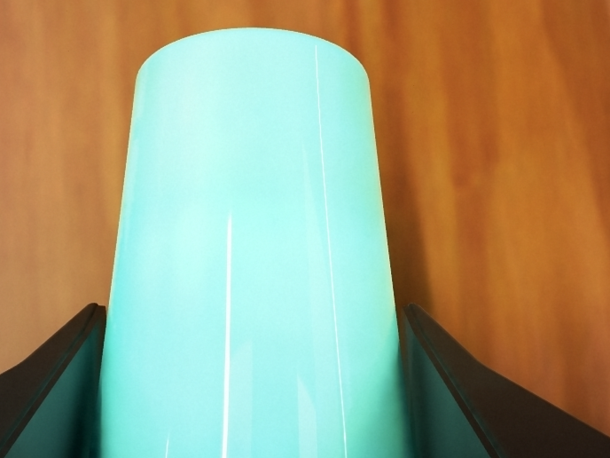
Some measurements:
Measured from the camera, the farther of the point at <293, 293> and the point at <82, 114> is the point at <82, 114>.
The range from the camera to the mint-green cup at <213, 225> is 5.5 inches.
Between the point at <25, 409> and the point at <539, 192>, the one that comes first in depth is the point at <25, 409>.
Measured from the camera, the point at <277, 246> is 5.4 inches away.
